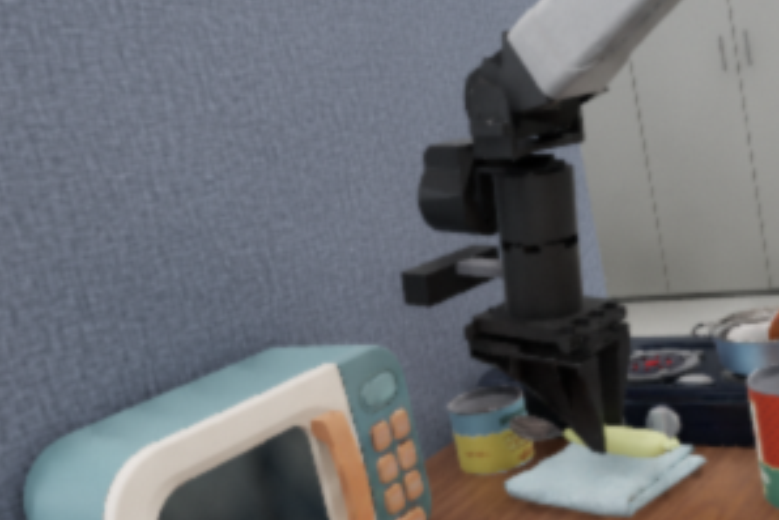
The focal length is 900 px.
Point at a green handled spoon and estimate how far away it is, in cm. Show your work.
Position in the image: (631, 442)
Endpoints: (607, 439), (676, 447)
Size in pixels = √((676 − 607)² + (447 − 439)²) = 69 px
Physical size ≈ 5.1 cm
Depth = focal length × physical size ÷ size in pixels = 900 × 5.1 ÷ 69 = 66.5 cm
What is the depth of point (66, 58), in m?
0.561
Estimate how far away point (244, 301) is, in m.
0.662
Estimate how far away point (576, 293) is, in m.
0.637
